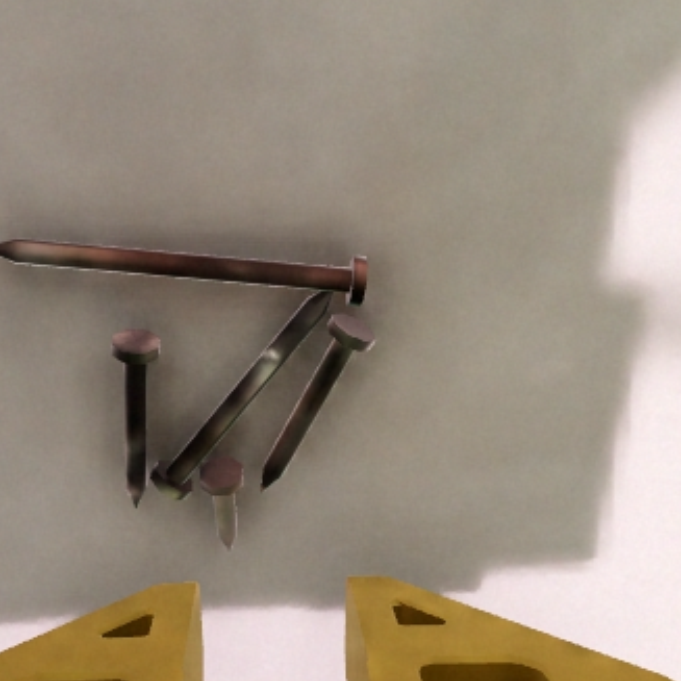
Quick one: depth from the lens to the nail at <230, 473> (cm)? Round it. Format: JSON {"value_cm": 10}
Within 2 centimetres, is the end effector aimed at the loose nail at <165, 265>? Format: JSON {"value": false}
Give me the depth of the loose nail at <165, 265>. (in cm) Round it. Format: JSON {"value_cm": 9}
